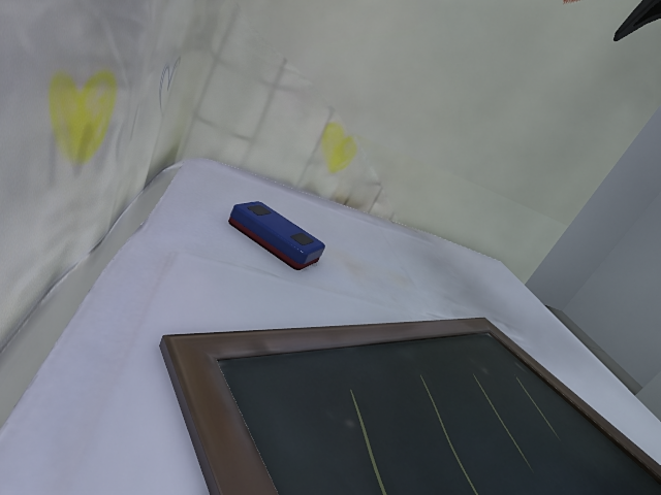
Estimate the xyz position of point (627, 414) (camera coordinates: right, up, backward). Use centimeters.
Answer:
(35.0, -19.6, -47.2)

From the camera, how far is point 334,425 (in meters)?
0.254

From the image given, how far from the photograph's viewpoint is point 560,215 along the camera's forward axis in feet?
2.674

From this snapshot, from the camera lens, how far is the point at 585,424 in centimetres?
39.1

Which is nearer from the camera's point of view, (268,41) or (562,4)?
(268,41)

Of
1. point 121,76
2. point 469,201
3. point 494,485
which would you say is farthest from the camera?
point 469,201

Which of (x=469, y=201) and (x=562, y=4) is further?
(x=469, y=201)

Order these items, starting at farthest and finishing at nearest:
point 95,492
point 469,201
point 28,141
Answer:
point 469,201 > point 28,141 > point 95,492

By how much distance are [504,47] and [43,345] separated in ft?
2.354

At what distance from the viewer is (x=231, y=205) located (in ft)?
1.628

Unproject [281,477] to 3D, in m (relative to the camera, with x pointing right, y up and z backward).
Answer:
(-0.025, -0.120, -0.208)

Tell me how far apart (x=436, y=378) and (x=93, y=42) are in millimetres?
374

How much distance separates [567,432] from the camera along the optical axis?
365mm

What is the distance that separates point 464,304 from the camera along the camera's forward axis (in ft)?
1.786

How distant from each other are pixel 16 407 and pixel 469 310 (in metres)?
0.479

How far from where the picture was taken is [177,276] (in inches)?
12.90

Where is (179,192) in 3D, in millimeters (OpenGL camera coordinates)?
(-173, 63, -458)

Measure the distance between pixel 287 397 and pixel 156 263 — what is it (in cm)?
16.0

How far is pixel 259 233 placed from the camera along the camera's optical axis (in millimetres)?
432

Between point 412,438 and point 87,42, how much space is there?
13.98 inches

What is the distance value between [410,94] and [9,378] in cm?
58.9

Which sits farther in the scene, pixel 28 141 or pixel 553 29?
pixel 553 29

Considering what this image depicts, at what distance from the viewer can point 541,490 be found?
284 mm
